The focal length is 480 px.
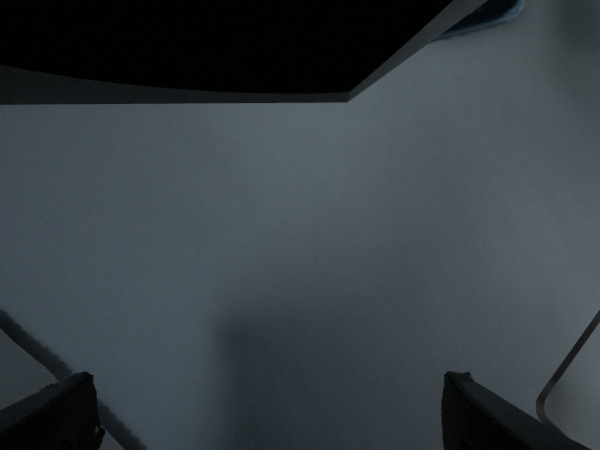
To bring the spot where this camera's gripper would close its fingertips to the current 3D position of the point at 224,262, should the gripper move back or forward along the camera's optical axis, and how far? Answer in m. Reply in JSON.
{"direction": "forward", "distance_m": 0.065}

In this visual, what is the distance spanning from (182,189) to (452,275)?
105 mm

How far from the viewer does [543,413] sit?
18.4cm

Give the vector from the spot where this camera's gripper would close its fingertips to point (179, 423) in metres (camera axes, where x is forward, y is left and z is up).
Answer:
(0.057, 0.034, -0.029)

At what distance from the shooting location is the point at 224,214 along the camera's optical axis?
170 millimetres

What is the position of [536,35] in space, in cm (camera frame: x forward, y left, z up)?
(20.1, -9.9, 7.9)

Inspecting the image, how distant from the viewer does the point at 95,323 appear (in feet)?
0.519

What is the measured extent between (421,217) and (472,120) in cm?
4.5

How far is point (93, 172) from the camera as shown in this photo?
0.534 ft

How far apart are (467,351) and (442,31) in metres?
0.181

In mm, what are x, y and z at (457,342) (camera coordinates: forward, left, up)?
(181, -59, -44)

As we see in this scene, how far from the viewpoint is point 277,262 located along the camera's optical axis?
0.171 m

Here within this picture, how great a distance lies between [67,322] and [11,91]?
6.24 inches

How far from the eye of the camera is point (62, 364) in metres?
0.155

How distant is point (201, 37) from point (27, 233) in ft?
0.534

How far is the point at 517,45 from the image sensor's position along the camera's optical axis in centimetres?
19.8

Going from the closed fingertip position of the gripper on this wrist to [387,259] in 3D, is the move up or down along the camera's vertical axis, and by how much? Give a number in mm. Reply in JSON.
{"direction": "up", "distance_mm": 24}

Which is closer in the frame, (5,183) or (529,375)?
(5,183)

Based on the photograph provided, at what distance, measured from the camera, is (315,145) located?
0.585 ft

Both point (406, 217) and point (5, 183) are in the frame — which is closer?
point (5, 183)

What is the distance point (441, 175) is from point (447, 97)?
0.032m

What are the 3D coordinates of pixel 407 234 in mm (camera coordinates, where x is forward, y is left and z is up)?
(181, -40, -4)

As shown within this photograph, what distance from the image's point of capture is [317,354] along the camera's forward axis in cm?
17.0

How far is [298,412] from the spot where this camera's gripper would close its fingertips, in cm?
7.0
